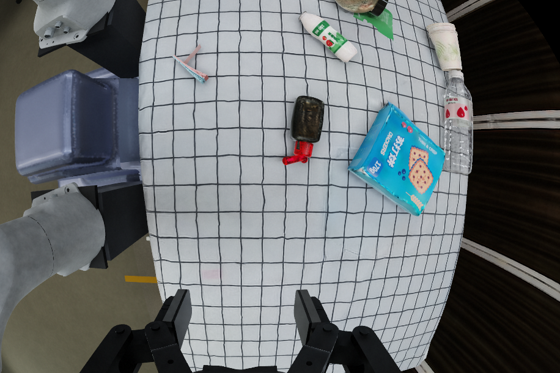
In the wrist view, the vertical jog that puts the tool tip in line with the black bottle seen at column 302, row 122 is 14.8cm up.
Relative to the end effector, the blue cracker box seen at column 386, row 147 falls on the right.
Relative to my fingers, the black bottle seen at column 302, row 122 is on my right.
The alignment correction needed for point column 236, row 350 in the gripper frame is 1.9cm to the left and 31.0cm down.
From the lens, point column 378, row 86 is about 35.4cm away.
